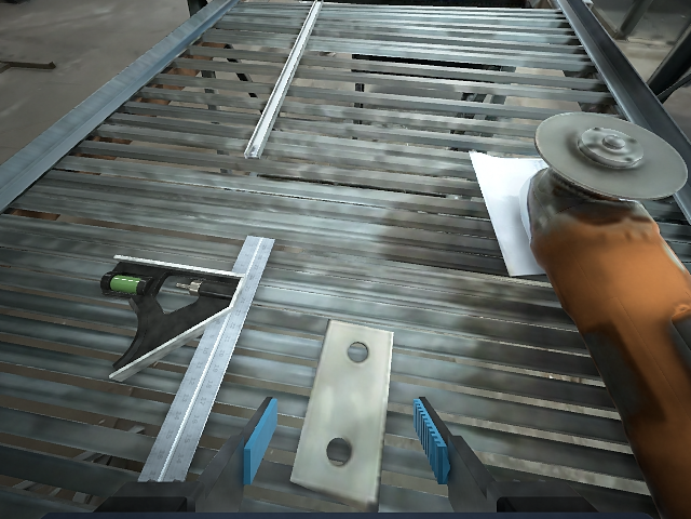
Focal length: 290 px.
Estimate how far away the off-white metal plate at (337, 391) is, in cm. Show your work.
Physical size ≈ 4.9 cm
Edges: (307, 407), (385, 423)
Size in the image = sqrt((385 - 307)^2 + (423 - 407)^2) = 80 px
Distance = focal length * physical size / size in the image = 290 * 4.9 / 80 = 17.8 cm
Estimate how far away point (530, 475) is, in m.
0.167
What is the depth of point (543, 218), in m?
0.225
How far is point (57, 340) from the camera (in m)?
0.213
